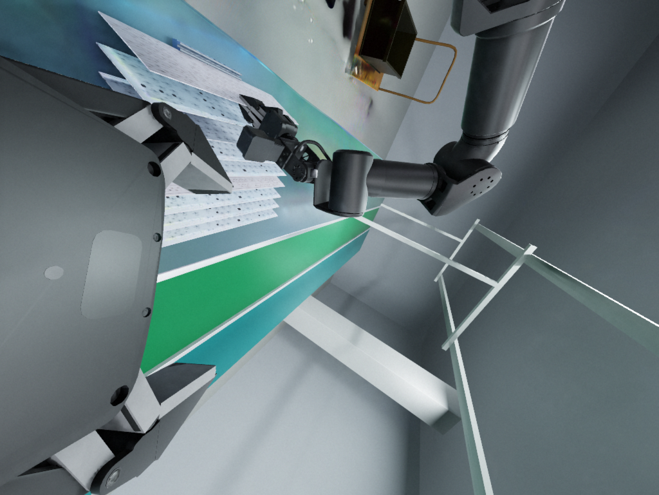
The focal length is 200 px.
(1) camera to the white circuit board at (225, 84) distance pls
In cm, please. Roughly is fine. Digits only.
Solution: 43
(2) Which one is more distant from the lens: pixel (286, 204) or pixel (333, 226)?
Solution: pixel (333, 226)
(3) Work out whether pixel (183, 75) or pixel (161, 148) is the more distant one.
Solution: pixel (183, 75)
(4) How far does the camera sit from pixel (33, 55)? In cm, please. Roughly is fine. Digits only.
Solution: 28
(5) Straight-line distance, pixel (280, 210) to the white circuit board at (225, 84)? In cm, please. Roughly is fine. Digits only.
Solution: 57
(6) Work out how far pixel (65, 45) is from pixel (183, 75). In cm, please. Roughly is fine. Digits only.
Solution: 15
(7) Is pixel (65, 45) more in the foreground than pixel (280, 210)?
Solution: Yes.
